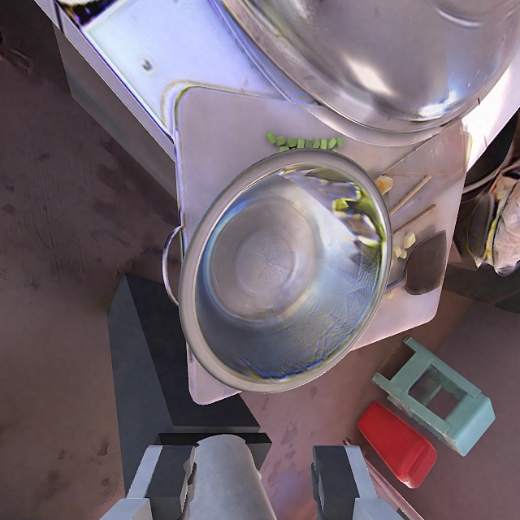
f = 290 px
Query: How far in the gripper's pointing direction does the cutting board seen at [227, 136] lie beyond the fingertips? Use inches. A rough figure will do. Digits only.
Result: 9
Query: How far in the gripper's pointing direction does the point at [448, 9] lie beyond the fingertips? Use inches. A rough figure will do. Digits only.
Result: 11
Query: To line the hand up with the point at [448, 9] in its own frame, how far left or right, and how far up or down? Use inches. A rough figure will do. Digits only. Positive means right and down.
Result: [8, -10]
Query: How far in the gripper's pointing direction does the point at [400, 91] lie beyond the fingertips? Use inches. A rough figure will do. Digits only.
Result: 11
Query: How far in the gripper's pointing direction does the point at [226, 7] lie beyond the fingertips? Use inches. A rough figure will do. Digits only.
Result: 9
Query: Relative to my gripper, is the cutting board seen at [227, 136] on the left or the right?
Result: left
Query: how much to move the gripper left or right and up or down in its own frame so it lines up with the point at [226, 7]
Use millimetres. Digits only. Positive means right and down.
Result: [-27, -228]
